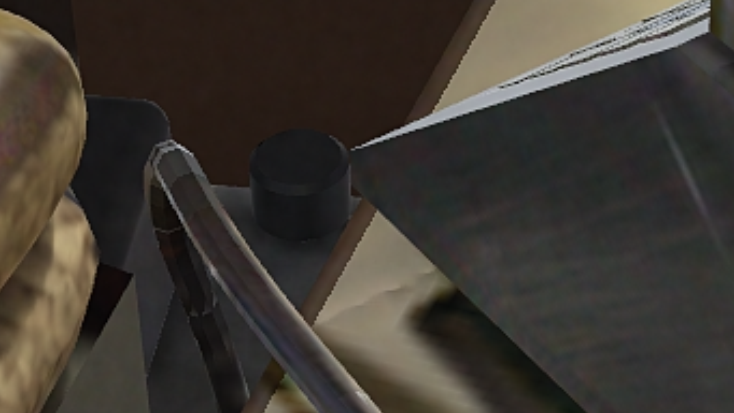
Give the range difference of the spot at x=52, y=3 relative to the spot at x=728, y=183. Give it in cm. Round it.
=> About 69 cm.
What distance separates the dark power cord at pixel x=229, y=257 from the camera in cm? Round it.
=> About 43 cm.
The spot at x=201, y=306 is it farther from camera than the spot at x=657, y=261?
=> Yes.
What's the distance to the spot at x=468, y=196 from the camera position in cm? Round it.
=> About 42 cm.
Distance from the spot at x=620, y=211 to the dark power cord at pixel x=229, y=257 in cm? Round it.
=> About 7 cm.
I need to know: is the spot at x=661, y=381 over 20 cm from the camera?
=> Yes.
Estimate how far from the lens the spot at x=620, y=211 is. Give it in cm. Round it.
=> About 39 cm.
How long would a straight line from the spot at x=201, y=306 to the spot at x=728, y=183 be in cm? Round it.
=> About 18 cm.
